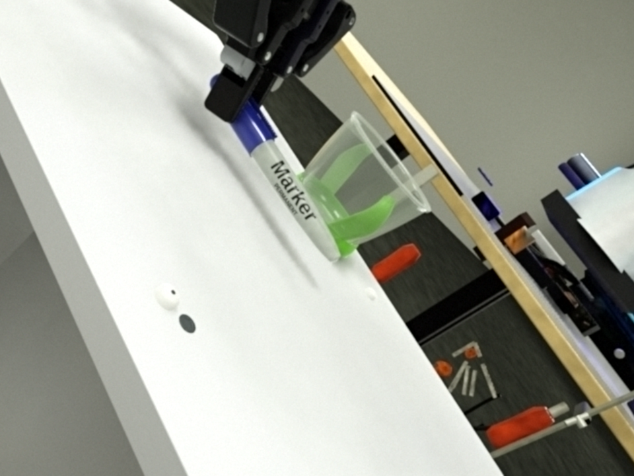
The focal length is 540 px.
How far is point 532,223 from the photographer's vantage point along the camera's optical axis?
2.181 feet

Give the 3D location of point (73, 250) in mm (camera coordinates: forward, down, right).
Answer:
(177, 4, -83)

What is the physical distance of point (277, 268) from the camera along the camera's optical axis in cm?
29.6

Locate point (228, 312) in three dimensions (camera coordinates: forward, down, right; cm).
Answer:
(22.6, 3.2, -3.8)

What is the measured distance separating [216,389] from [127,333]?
4.0 centimetres

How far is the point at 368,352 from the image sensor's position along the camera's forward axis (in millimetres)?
330

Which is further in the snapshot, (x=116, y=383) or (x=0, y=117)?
(x=0, y=117)

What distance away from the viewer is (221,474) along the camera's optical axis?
0.166 m

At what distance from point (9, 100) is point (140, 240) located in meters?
0.071

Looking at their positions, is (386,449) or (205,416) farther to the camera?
(386,449)

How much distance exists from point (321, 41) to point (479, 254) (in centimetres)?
43.4

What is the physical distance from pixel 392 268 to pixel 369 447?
18.62 inches

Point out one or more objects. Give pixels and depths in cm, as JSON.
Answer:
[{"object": "marker", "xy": [267, 164], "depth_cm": 31.0}]

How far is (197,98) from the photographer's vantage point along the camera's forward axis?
0.360 meters

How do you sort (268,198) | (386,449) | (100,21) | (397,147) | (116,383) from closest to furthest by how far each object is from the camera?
1. (116,383)
2. (386,449)
3. (100,21)
4. (268,198)
5. (397,147)

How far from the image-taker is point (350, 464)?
0.763 feet

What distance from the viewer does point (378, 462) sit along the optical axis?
25.4cm

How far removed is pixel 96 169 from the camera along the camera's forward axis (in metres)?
0.210
